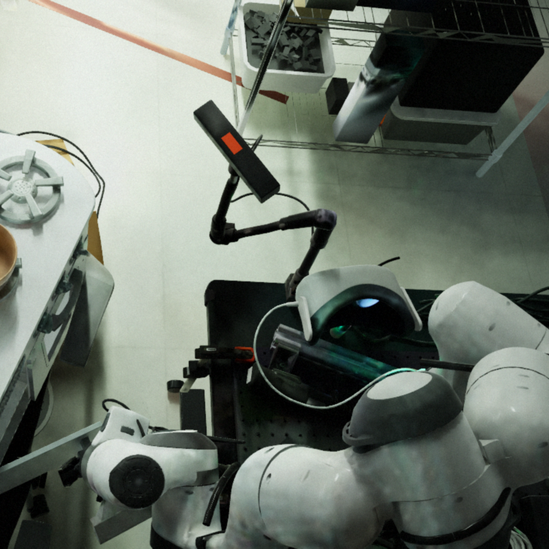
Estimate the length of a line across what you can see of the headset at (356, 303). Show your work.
True span ≈ 20.7 cm
Opposite edges: (298, 308), (410, 299)
Apparent span = √((410 − 298)² + (308 − 299)²) = 112 px
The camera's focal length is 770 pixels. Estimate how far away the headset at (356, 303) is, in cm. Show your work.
Depth = focal length × true span ÷ apparent span = 770 × 20.7 ÷ 112 = 142.3 cm
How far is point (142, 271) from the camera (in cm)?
232.0
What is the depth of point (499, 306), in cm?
100.9
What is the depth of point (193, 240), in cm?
239.4
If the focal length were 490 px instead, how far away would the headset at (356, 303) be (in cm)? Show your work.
Depth = focal length × true span ÷ apparent span = 490 × 20.7 ÷ 112 = 90.6 cm
